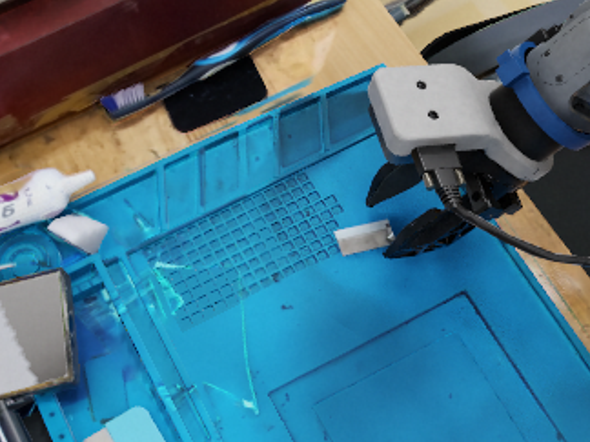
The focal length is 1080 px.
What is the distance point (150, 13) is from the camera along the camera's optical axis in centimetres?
69.9

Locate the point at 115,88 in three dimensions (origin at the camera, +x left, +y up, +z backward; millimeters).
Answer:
(122, 91, -743)

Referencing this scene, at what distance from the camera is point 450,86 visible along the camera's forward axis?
0.577 meters

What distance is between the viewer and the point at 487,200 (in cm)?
59.3

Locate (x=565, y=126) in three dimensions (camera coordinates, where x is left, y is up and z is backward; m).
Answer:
(-0.142, 0.050, -0.567)

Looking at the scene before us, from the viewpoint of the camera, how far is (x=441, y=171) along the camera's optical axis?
1.818ft

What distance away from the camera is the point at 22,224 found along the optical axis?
0.684m

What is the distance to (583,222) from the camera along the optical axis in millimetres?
1063

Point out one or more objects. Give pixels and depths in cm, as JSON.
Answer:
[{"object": "black framed phone screen", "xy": [0, 330], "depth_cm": 65.0}, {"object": "silver metal blade", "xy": [383, 233], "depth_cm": 68.5}]

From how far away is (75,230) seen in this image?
68.8cm

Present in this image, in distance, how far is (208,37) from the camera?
2.457 ft
